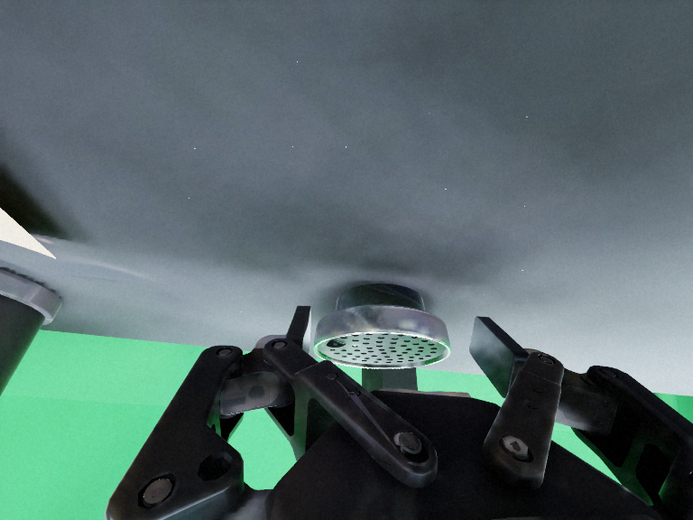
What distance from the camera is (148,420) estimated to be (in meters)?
0.376

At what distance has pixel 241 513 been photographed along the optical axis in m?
0.061

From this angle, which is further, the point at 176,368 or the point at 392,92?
the point at 176,368

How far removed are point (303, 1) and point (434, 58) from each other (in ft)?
0.116

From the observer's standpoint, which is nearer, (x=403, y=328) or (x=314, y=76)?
(x=314, y=76)

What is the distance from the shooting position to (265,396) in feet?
0.343

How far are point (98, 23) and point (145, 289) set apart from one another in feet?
0.580

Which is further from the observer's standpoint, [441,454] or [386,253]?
[386,253]

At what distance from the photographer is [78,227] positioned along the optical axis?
15.0 cm

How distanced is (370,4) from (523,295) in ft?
0.620

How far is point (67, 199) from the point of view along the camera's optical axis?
0.433 ft

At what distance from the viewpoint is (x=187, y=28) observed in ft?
0.245

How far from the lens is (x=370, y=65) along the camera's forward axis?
8.0 cm

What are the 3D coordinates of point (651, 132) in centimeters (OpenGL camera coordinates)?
(9.7, 4.1, -9.4)

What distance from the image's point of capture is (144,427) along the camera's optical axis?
372 mm

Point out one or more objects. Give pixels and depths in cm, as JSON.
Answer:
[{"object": "round perforated disc", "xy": [420, 338], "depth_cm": 17.4}]

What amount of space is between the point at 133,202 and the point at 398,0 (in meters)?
0.129

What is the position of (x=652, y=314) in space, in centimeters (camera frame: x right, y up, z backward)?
(22.3, -4.0, -21.6)
